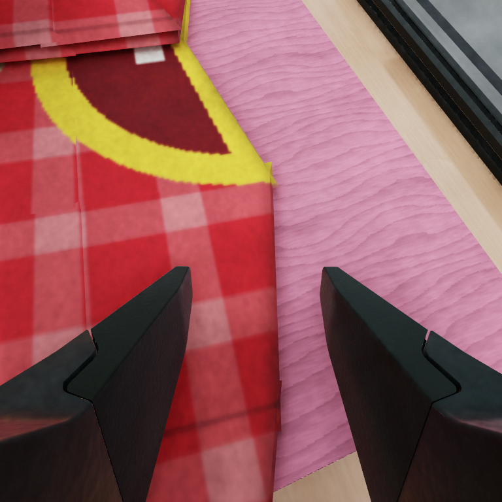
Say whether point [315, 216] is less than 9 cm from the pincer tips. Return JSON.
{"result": true}
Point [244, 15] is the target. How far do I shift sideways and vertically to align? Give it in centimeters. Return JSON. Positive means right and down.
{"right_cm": -0.4, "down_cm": -6.9}
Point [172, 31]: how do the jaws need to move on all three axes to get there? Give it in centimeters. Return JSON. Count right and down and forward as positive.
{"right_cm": -3.5, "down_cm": -6.2, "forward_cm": 10.2}
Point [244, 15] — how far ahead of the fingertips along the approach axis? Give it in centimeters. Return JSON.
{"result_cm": 13.0}
